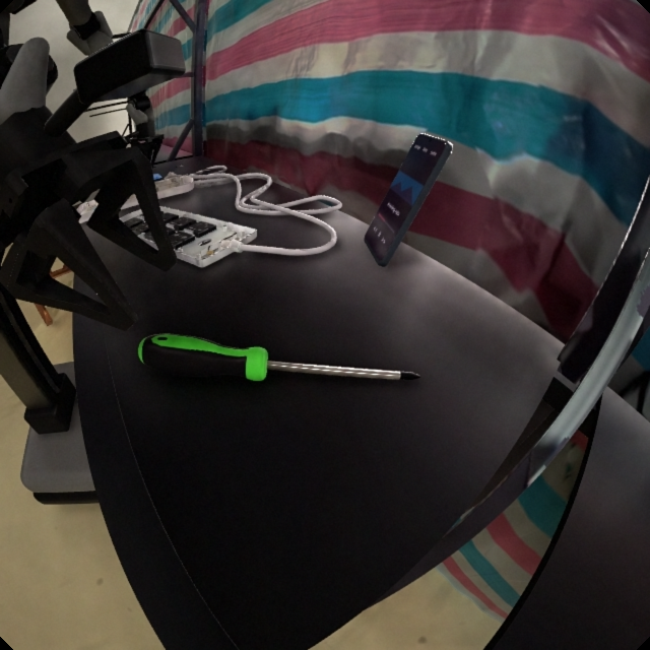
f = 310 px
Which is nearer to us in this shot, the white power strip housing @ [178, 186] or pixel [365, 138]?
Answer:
pixel [365, 138]
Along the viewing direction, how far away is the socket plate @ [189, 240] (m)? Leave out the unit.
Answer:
0.352
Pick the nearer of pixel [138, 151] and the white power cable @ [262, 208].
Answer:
pixel [138, 151]
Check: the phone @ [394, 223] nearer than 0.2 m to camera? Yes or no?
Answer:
no
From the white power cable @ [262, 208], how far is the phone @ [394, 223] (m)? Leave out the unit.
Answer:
0.229
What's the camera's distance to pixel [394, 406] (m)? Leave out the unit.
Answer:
0.198
